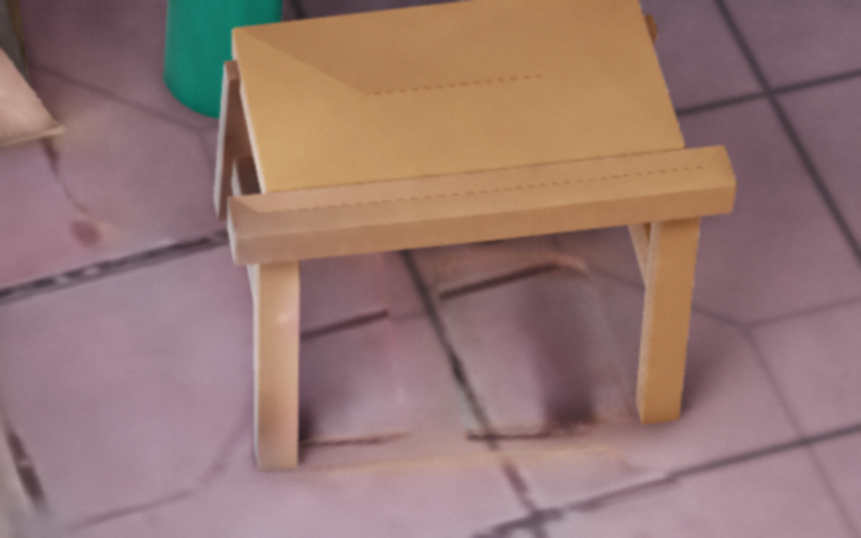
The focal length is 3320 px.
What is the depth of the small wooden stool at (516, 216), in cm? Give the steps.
True size: about 32.1 cm
Endpoints: (232, 251), (737, 189)
Size in pixels = sqrt((737 - 232)^2 + (251 - 189)^2) = 509 px
Distance from the camera = focal length * true size / size in pixels = 3320 * 32.1 / 509 = 209.4 cm
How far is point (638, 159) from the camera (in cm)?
210.0
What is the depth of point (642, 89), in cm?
214.0
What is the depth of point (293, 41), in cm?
215.5
